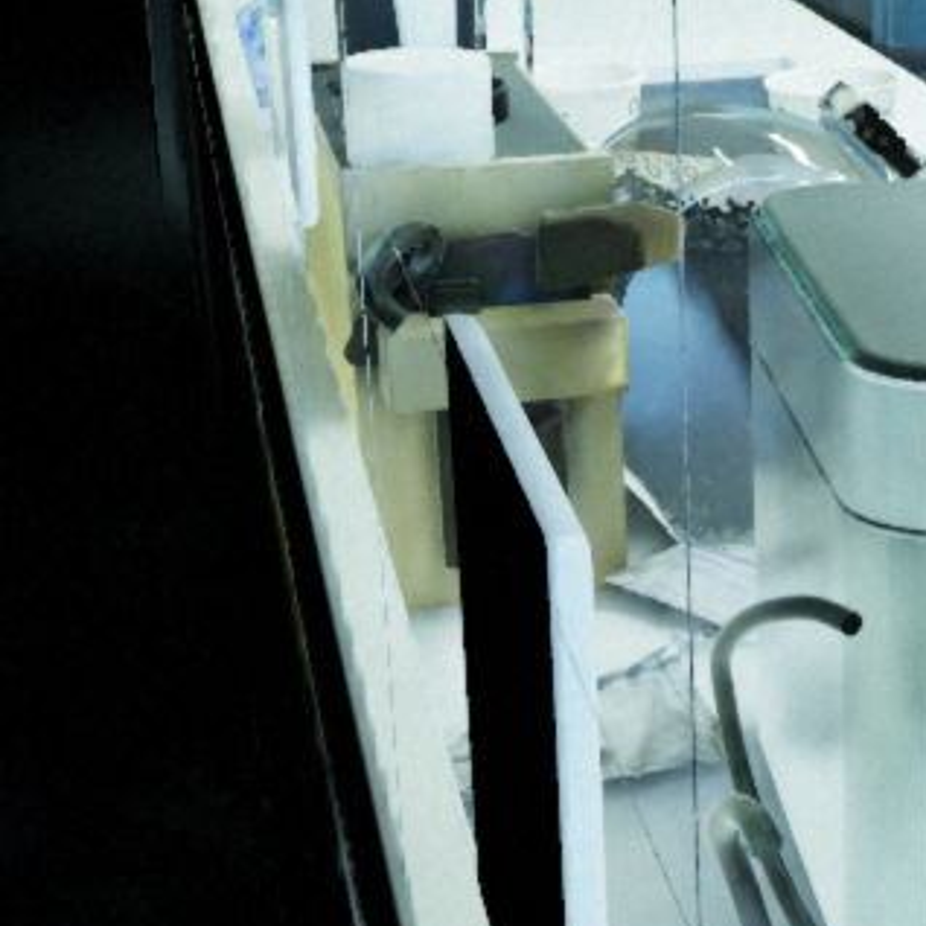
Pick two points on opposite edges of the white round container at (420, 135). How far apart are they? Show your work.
Real size ≈ 2.7 cm
Opposite edges: (417, 99), (421, 162)
Size in pixels = √((421 - 417)² + (162 - 99)²) = 63 px
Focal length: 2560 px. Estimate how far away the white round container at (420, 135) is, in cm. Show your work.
Distance = focal length × real size / size in pixels = 2560 × 2.7 / 63 = 109.7 cm
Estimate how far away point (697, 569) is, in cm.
115.5
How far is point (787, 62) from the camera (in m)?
2.375
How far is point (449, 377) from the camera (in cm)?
45.2
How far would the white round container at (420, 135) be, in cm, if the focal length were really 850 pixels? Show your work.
Distance = focal length × real size / size in pixels = 850 × 2.7 / 63 = 36.4 cm
